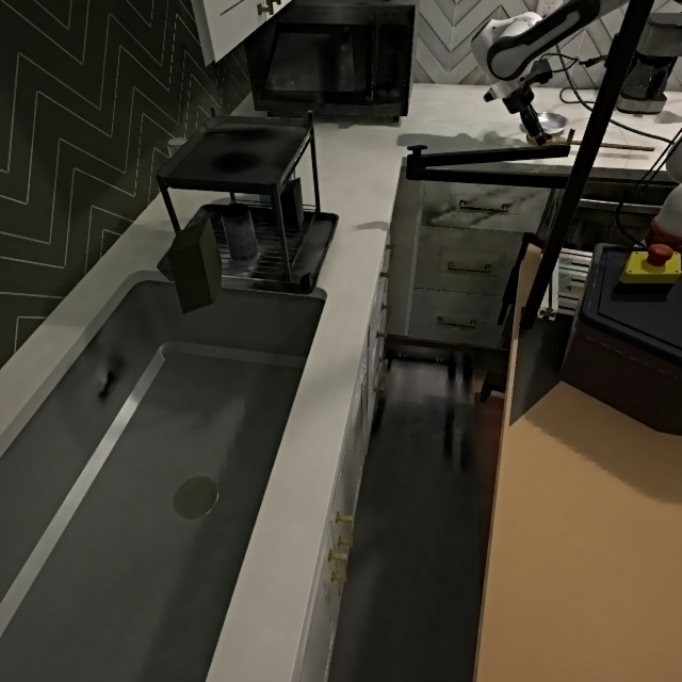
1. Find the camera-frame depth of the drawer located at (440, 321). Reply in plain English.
That's 5.9 feet.
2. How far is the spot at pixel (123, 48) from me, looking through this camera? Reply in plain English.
Looks like 3.4 feet.
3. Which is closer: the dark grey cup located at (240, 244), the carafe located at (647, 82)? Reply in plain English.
Closer: the dark grey cup
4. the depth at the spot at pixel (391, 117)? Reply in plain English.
It's roughly 5.1 feet from the lens.
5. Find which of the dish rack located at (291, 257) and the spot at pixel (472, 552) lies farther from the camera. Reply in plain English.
The spot at pixel (472, 552), by depth.
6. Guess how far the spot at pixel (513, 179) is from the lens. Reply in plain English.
Close to 3.0 feet.
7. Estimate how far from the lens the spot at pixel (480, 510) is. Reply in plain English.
Approximately 5.1 feet.
